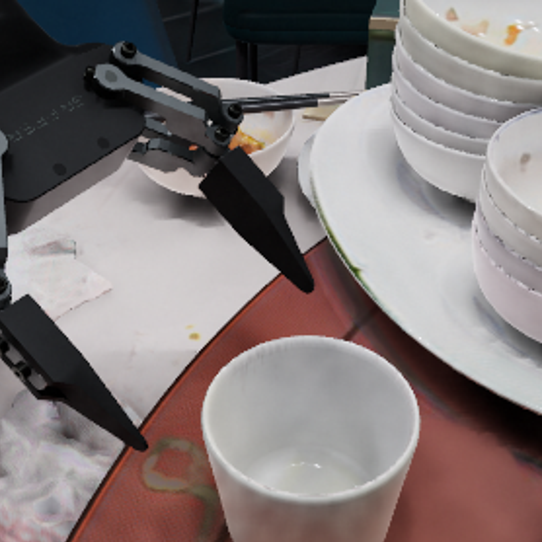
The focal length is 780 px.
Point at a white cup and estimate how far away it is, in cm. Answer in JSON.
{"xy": [297, 437], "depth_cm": 31.8}
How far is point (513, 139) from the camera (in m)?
0.352
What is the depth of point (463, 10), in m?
0.435
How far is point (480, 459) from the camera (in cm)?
33.0
